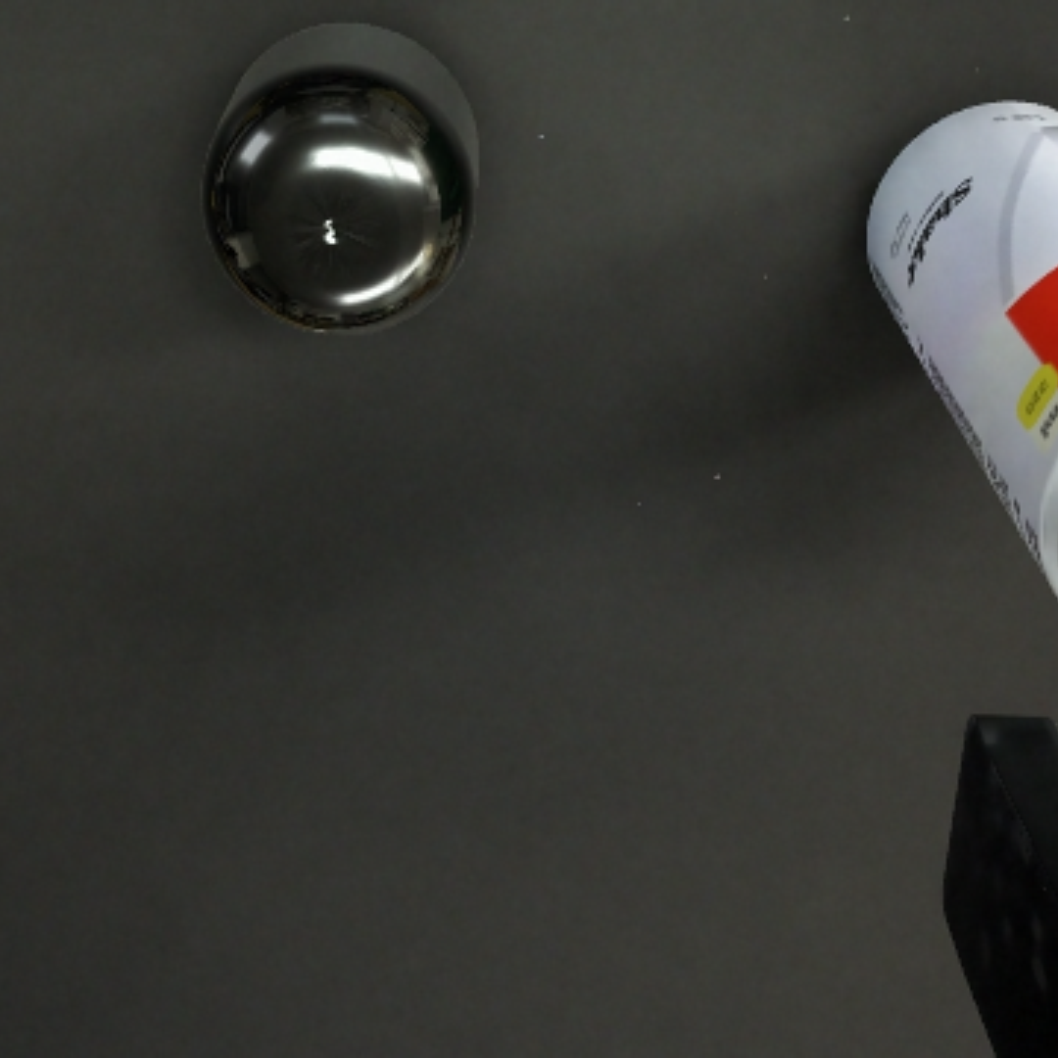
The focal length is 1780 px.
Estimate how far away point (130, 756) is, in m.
0.436
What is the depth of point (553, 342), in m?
0.386
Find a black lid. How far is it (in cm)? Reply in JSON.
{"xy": [327, 130], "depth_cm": 31.5}
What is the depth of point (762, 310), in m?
0.383
